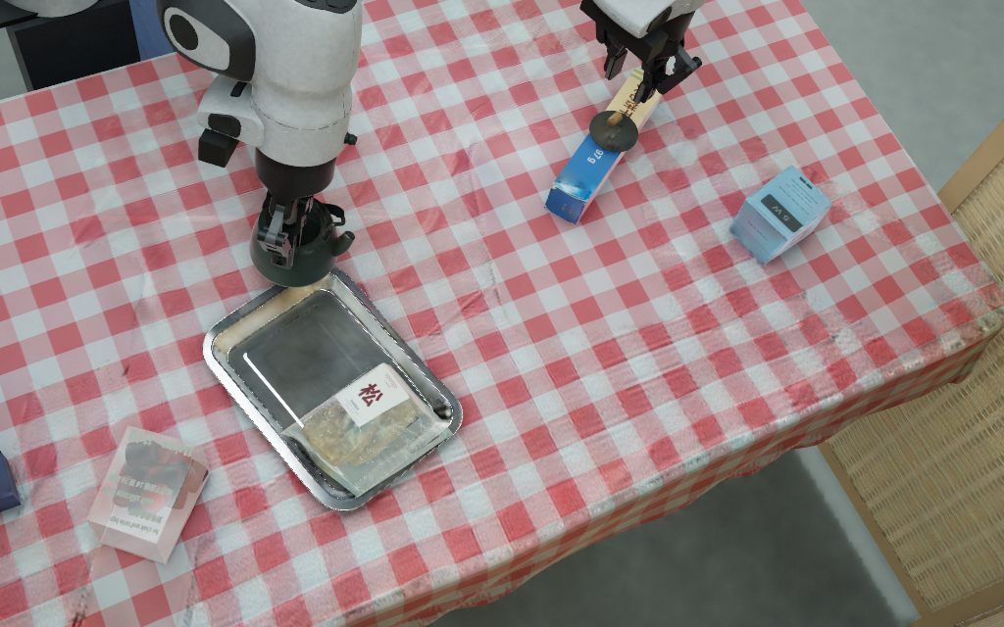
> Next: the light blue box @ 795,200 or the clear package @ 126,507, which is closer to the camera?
the clear package
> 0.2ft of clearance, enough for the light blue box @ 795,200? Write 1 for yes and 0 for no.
0
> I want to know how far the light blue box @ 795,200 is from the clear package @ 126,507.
2.7ft
